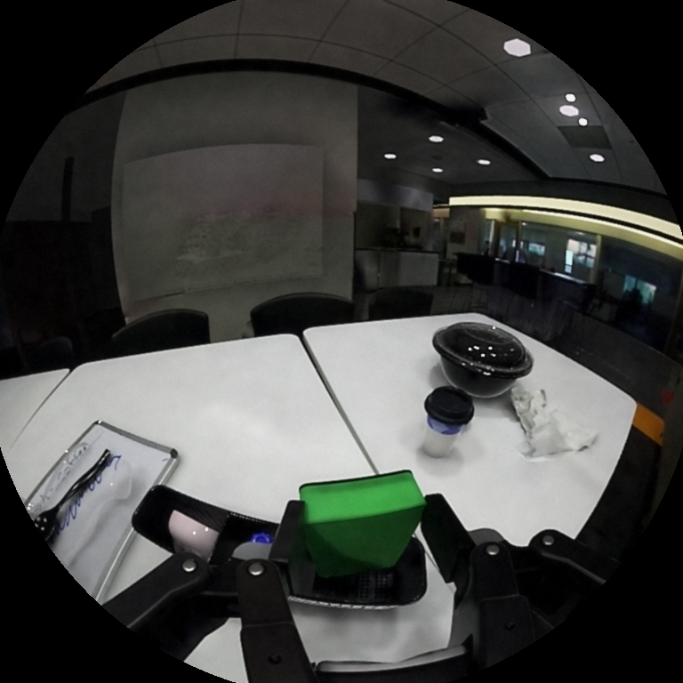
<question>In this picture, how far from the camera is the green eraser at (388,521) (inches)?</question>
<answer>approx. 3.4 in</answer>
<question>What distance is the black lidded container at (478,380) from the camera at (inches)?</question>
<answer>approx. 18.0 in</answer>
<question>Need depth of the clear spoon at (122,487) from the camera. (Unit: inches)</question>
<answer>approx. 8.7 in</answer>
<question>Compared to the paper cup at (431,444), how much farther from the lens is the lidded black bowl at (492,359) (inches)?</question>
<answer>approx. 3.3 in</answer>
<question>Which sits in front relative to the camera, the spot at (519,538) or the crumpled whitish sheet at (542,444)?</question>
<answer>the spot at (519,538)</answer>
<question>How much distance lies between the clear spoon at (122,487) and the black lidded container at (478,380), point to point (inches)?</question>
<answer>approx. 26.9 in</answer>
